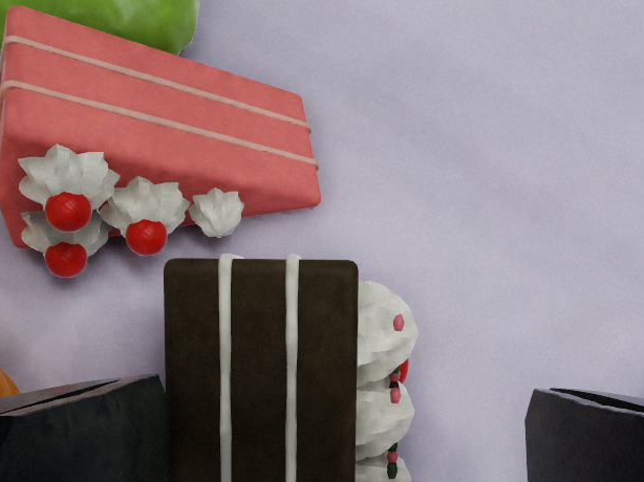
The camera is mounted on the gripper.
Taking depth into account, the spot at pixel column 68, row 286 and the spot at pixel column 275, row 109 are 6 centimetres apart.
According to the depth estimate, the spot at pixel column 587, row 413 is 9 centimetres from the camera.
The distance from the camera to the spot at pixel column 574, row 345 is 16 centimetres.
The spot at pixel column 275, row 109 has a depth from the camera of 18 centimetres.
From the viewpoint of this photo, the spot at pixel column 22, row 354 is 16 centimetres away.
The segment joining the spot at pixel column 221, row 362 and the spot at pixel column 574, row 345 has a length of 8 centimetres.
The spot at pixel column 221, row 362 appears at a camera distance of 12 centimetres.
